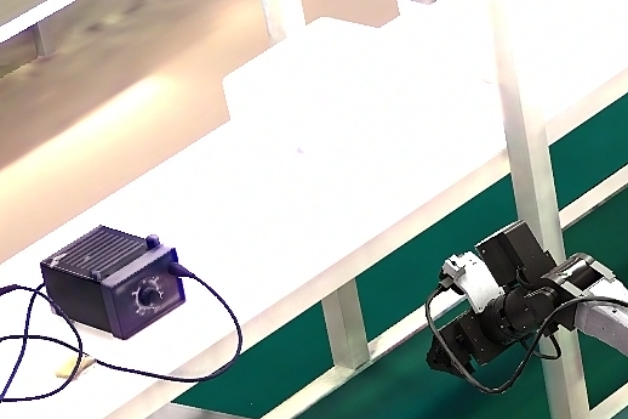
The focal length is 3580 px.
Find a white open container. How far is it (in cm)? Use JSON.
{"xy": [337, 58], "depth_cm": 481.5}
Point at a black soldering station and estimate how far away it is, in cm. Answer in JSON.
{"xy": [118, 273], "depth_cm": 428.0}
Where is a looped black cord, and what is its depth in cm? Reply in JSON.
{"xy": [81, 351], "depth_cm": 424.4}
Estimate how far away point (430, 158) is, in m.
4.592
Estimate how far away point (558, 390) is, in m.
4.792
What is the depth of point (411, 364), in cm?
508.3
